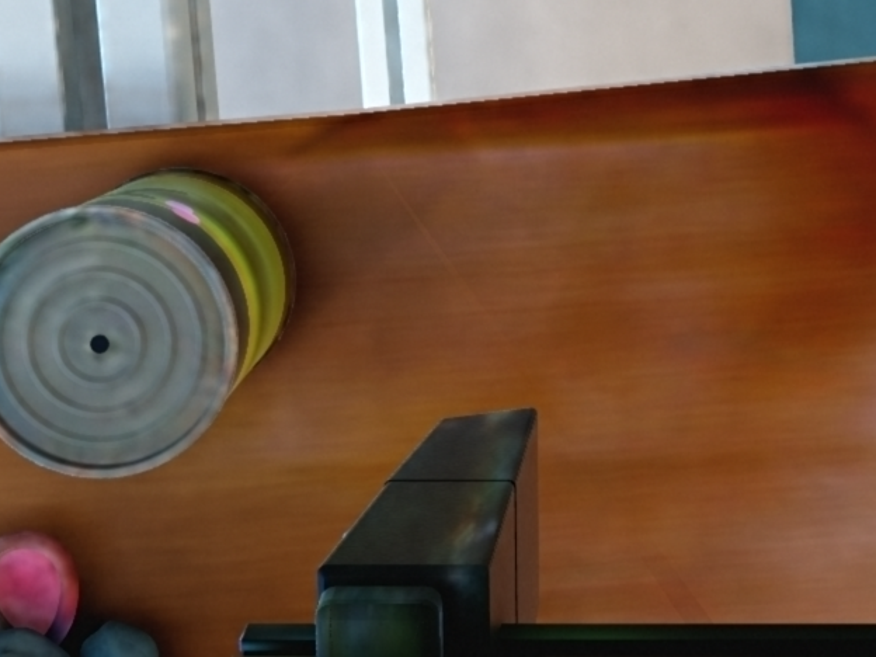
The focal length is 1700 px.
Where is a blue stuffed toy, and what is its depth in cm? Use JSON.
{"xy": [17, 588], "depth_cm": 31.5}
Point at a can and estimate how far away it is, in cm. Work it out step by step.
Position in the image: (114, 360)
Opposite edges: (81, 205), (186, 449)
Apparent size = sqrt((186 - 81)^2 + (449 - 205)^2) = 266 px
Actual size ≈ 4.1 cm
Distance = focal length * actual size / apparent size = 1700 * 4.1 / 266 = 26.2 cm
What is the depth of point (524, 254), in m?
0.32
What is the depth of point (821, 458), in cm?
32.8
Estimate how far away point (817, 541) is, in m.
0.33
